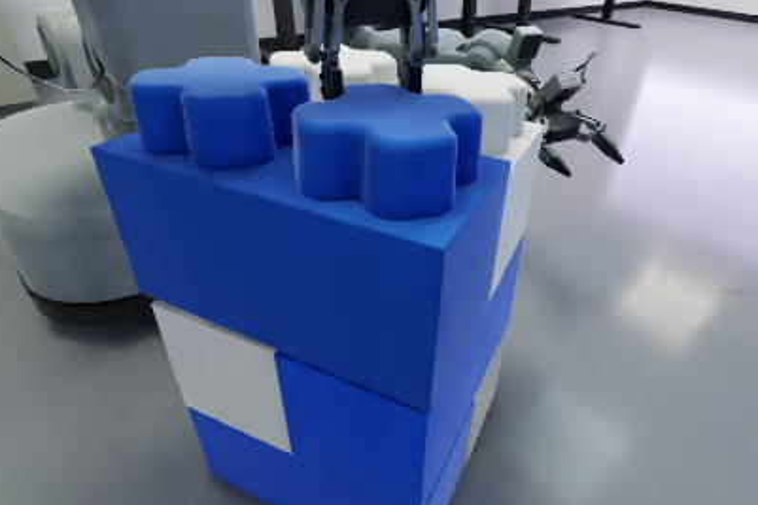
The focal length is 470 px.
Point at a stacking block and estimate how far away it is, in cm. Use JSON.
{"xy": [356, 260], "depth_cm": 32.0}
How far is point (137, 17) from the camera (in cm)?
59.3
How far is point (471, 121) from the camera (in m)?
0.335
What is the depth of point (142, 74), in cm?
37.2
